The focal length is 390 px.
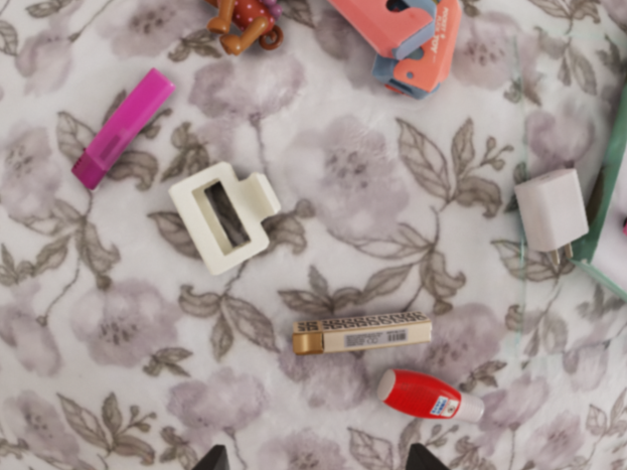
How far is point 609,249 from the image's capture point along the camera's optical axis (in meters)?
0.243

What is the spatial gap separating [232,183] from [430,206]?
0.119 meters

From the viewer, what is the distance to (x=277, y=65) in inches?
8.55

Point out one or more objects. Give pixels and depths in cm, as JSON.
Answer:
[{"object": "magenta plastic lighter", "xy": [112, 135], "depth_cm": 20.3}, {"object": "red bottle", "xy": [399, 396], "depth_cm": 22.3}, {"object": "white plug charger", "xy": [541, 219], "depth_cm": 21.1}, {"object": "thin rectangular box", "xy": [386, 334], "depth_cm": 21.7}]

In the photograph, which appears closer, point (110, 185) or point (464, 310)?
point (110, 185)

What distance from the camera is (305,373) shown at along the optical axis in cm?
23.8

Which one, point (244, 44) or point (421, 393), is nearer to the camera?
point (244, 44)

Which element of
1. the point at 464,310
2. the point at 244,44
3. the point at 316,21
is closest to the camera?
the point at 244,44

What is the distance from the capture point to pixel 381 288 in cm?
23.6

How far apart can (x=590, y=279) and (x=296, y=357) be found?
227 millimetres

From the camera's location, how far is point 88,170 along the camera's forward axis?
204 mm

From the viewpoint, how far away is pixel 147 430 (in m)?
0.236

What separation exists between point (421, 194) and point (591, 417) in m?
0.267

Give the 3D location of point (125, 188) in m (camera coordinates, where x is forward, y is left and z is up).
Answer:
(0.219, 0.115, 0.027)

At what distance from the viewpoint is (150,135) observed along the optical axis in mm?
216

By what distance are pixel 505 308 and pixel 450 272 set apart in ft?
0.175

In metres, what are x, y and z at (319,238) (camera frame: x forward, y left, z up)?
(0.230, -0.004, -0.002)

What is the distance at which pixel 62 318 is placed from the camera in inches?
8.79
